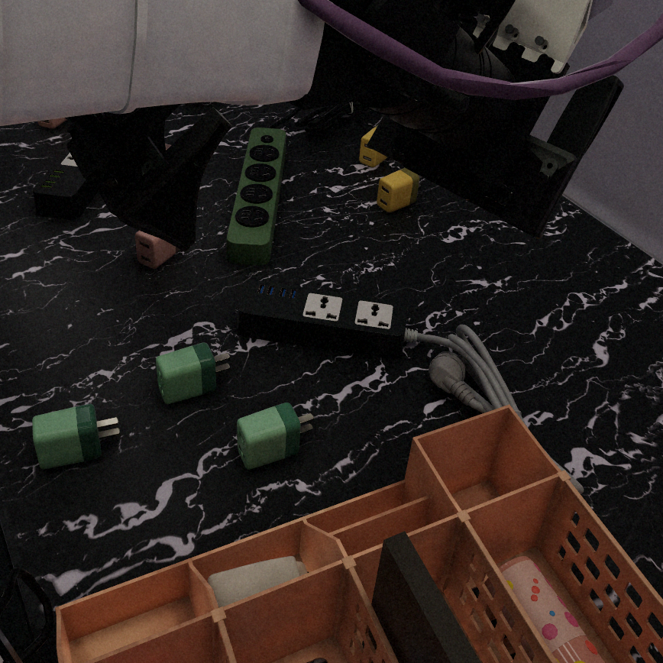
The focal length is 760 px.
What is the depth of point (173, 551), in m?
0.543
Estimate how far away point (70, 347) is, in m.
0.690
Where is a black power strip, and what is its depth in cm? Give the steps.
Position in the image: (268, 302)
Edges: (238, 306), (417, 333)
Size in the image = √((417 - 238)² + (333 - 306)²) = 181 px
Actual size ≈ 17.1 cm
Depth = focal length · actual size / size in the image = 760 · 17.1 / 181 = 71.8 cm
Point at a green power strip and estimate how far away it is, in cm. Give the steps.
Position in the image: (259, 228)
Edges: (236, 193), (278, 199)
Size in the image = √((278 - 236)² + (199 - 193)²) = 42 px
Actual size ≈ 4.8 cm
Depth = focal length · actual size / size in the image = 760 · 4.8 / 42 = 86.9 cm
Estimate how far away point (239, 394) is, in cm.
66.4
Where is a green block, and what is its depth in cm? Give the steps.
Position in the image: (63, 436)
Edges: (70, 407), (82, 461)
Size in the image = √((82 - 70)² + (461 - 407)²) = 55 px
Actual size ≈ 4.4 cm
Depth = focal length · actual size / size in the image = 760 · 4.4 / 55 = 60.8 cm
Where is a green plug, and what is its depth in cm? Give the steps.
Position in the image: (260, 437)
Edges: (237, 446), (300, 425)
Size in the image = √((300 - 237)² + (446 - 425)²) = 66 px
Actual size ≈ 5.5 cm
Depth = focal length · actual size / size in the image = 760 · 5.5 / 66 = 63.3 cm
